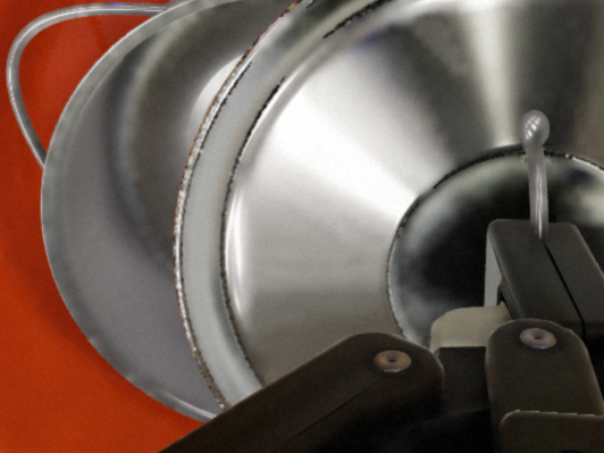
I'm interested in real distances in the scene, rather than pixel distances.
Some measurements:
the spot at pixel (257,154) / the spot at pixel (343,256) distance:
2cm
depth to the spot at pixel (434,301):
18cm
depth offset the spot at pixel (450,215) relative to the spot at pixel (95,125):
-11cm
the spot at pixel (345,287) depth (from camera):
18cm
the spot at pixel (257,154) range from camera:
17cm
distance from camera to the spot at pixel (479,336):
14cm
